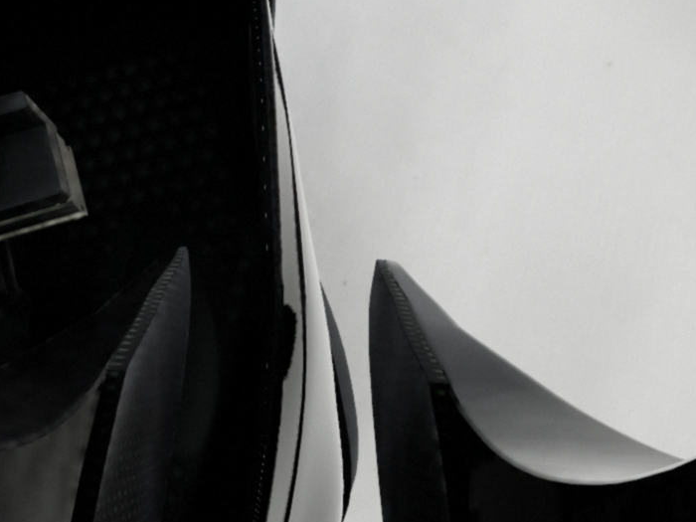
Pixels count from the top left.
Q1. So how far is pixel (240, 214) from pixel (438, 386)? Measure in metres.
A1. 0.114 metres.

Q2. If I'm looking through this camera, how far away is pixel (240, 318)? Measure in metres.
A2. 0.195 metres.

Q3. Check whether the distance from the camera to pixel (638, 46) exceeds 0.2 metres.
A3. Yes.

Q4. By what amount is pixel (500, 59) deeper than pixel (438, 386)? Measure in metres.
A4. 0.282 metres.

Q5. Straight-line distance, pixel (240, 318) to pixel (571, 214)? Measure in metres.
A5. 0.186 metres.

